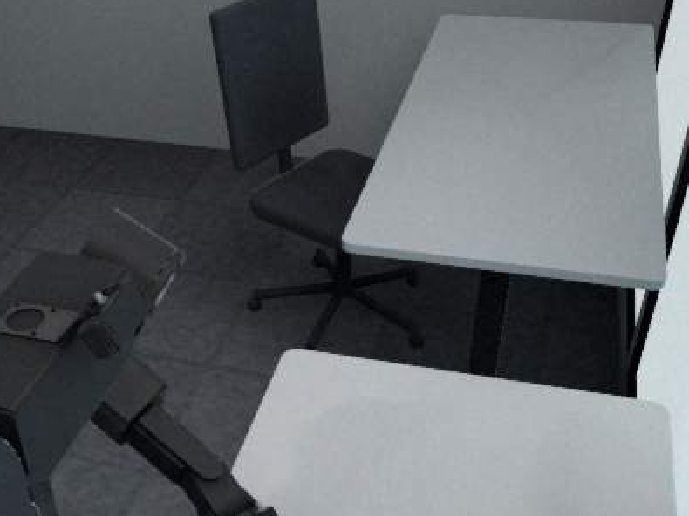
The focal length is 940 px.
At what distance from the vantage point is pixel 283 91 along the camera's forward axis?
2963mm

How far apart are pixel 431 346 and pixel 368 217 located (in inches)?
35.65

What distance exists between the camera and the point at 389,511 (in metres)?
1.48

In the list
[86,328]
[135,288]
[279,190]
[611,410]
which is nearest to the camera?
[86,328]

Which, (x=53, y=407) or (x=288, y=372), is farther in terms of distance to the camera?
(x=288, y=372)

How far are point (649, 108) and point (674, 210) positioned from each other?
451 millimetres

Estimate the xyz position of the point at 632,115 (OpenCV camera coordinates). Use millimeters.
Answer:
(785, -384, 2762)

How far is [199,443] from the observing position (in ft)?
4.50

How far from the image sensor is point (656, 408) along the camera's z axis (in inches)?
67.44

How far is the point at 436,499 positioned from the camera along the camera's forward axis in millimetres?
1509

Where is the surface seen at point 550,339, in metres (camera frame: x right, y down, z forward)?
(0.657, 0.267, 3.113)

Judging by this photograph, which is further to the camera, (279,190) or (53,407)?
(279,190)

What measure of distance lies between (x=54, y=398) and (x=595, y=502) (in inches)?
37.77

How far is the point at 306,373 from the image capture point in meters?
1.77

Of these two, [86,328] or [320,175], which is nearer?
[86,328]

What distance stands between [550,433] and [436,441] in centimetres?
19.7

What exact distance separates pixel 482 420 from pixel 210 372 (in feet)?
4.67

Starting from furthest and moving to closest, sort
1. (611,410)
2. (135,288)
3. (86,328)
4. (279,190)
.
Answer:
(279,190), (611,410), (135,288), (86,328)

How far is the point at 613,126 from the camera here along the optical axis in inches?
106.48

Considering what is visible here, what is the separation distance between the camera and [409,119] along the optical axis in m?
2.75

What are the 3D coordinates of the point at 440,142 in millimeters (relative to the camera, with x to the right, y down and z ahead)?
(252, -308, 2624)

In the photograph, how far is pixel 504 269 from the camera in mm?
2123

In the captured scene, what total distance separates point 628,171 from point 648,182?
6.4 cm
